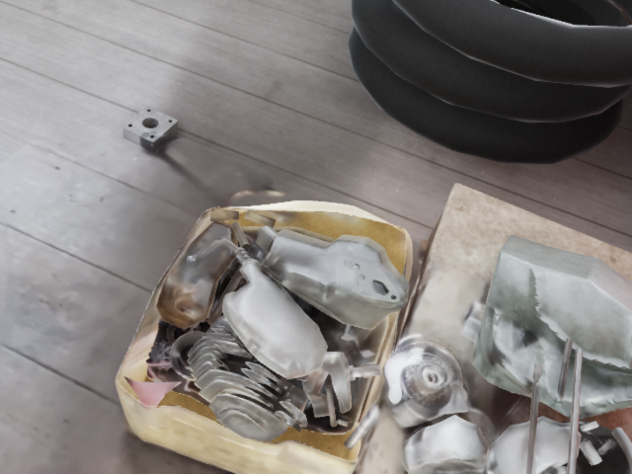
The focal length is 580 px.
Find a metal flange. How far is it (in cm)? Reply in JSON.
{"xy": [151, 130], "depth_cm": 97.0}
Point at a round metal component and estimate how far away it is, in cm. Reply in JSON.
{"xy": [425, 379], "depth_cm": 58.6}
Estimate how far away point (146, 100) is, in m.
1.058
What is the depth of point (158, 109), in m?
1.046
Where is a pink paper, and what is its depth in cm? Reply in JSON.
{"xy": [145, 391], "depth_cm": 59.9}
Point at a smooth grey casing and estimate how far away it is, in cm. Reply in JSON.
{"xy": [274, 326], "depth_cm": 56.8}
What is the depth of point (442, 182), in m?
1.011
